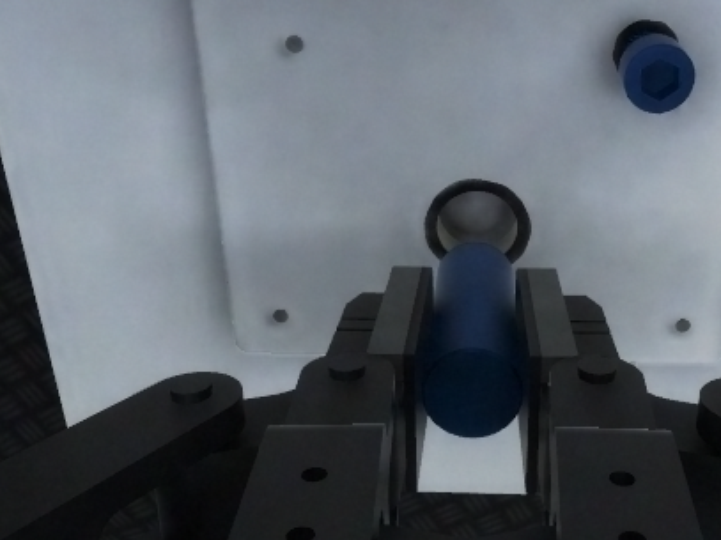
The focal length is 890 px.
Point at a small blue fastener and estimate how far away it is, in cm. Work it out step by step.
Pixel: (670, 69)
Endpoints: (628, 97), (679, 46)
Size in the image = √((679 - 628)² + (97 - 46)²) = 72 px
Actual size ≈ 1.2 cm
Distance from the camera = focal length · actual size / size in the image = 890 · 1.2 / 72 = 14.8 cm
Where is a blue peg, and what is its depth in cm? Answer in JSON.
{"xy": [466, 402], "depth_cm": 13.6}
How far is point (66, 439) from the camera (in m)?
0.098
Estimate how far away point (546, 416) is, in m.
0.115
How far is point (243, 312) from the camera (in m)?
0.200
